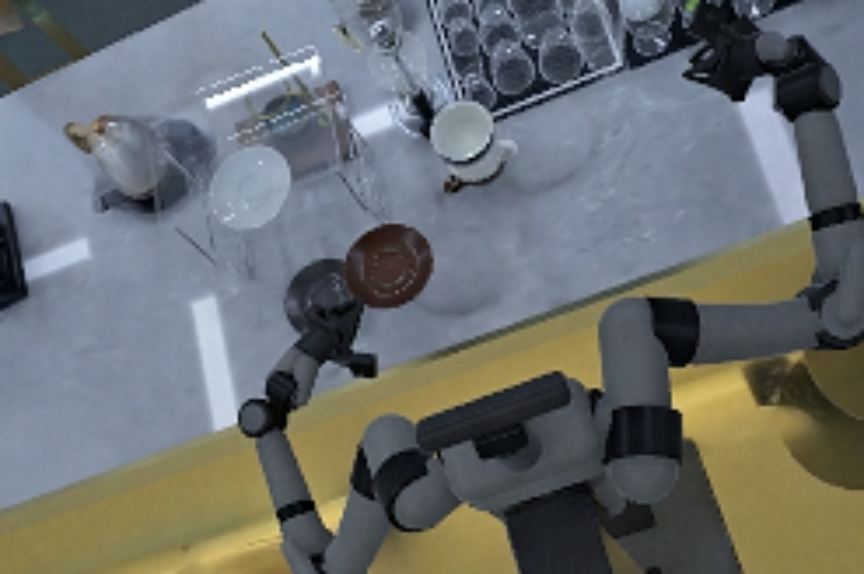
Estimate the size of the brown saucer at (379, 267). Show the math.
True size ≈ 15.5 cm
Edges: (343, 266), (433, 266)
Size in pixels = 433 - 343 = 90 px
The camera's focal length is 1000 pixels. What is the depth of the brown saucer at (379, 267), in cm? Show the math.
Depth = focal length * true size / size in pixels = 1000 * 15.5 / 90 = 172.2 cm
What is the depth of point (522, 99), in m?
1.779
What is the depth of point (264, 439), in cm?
157.6
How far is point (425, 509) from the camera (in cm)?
126.4
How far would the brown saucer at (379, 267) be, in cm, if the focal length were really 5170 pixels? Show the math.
Depth = focal length * true size / size in pixels = 5170 * 15.5 / 90 = 890.4 cm
